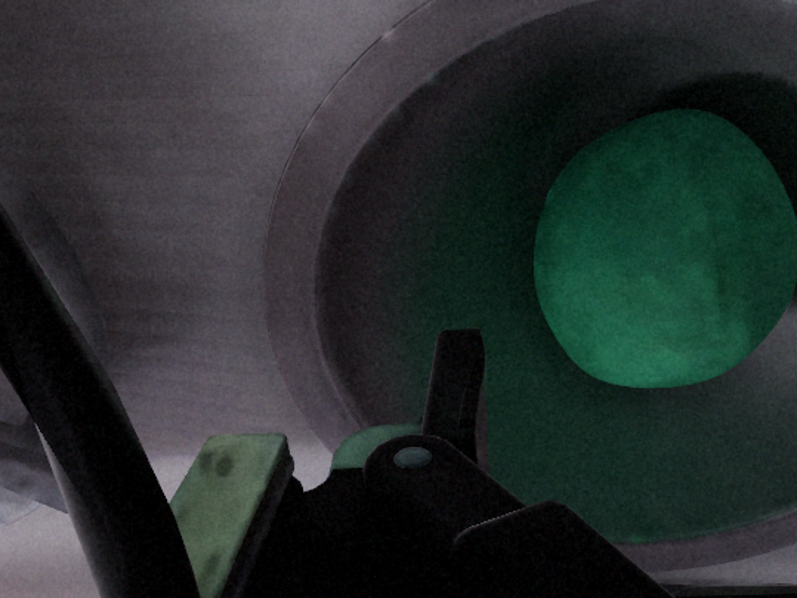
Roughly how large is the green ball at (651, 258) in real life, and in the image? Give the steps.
Real size ≈ 6.2 cm
Edges: (542, 313), (786, 191)
Size in the image = √((786 − 542)² + (313 − 191)²) = 273 px
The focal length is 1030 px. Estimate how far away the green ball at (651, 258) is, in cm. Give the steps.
Depth = focal length × real size ÷ size in the image = 1030 × 6.2 ÷ 273 = 23.4 cm
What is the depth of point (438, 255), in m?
0.27
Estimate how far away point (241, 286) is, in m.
0.22
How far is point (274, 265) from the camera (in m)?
0.22
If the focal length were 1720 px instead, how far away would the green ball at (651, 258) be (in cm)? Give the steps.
Depth = focal length × real size ÷ size in the image = 1720 × 6.2 ÷ 273 = 39.1 cm
